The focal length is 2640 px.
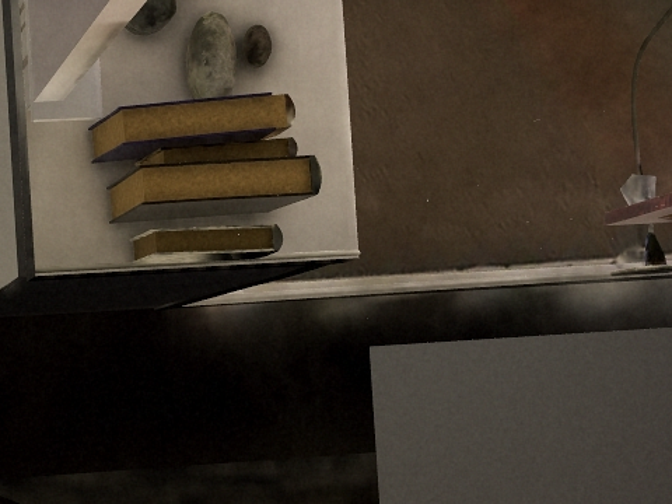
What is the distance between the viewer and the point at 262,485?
2733 millimetres

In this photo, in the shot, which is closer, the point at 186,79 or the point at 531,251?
the point at 186,79

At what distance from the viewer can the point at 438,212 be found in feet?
12.099

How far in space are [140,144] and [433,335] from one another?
151.3 cm

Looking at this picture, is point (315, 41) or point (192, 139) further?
point (315, 41)

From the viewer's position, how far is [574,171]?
3.731 metres

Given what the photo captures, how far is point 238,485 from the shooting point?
109.29 inches

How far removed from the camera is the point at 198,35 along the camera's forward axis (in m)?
2.373

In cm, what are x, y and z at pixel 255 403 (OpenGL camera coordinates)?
(-11.0, -20.8, -362.0)

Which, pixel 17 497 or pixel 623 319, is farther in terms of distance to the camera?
pixel 623 319

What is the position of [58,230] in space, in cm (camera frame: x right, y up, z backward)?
(-24.9, 1.9, -237.4)

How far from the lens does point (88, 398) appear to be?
3.574 metres

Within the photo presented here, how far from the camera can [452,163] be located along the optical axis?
3.696m

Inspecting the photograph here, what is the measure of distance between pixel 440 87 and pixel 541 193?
20.7 cm

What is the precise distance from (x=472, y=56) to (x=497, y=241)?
10.31 inches

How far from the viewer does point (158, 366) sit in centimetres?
359.6

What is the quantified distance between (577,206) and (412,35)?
0.336 m
